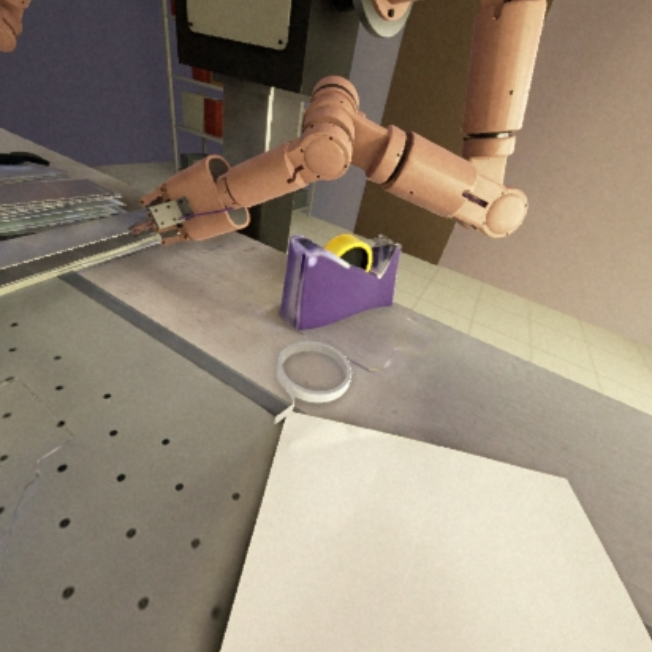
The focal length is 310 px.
Going by depth from the camera, is the grey sheet located at (15,249) the nearer one relative to the white tape roll located at (298,393)?
Answer: nope
Of the purple tape dispenser located at (350,287) and the spot at (280,613), which sits deeper in the scene?
Answer: purple tape dispenser located at (350,287)
I need the actual distance from the grey sheet located at (15,249) to the purple tape dispenser located at (350,287), not the on-screen one. [inches] Just the number.
Answer: 17.1
I need to know: is the spot at (611,589) nearer the camera than the spot at (450,179) is?
Answer: yep
